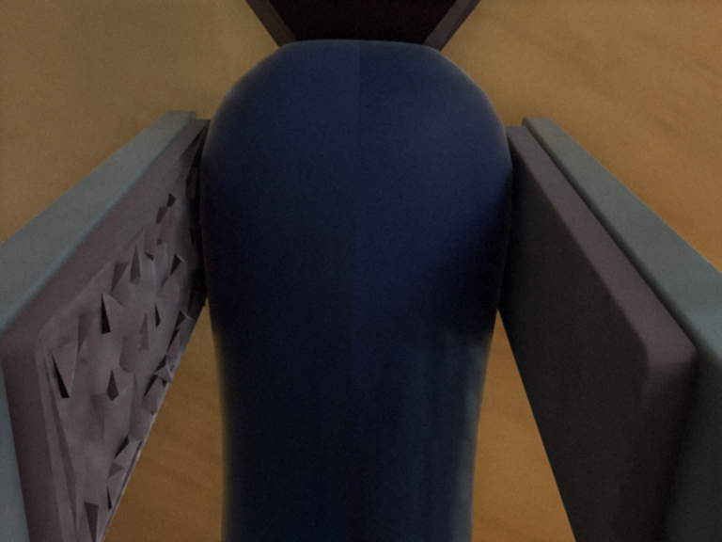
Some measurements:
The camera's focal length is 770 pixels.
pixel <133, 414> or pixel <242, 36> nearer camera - pixel <133, 414>
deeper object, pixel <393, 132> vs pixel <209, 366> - pixel <209, 366>
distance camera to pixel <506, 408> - 14.2 cm
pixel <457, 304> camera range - 7.4 cm
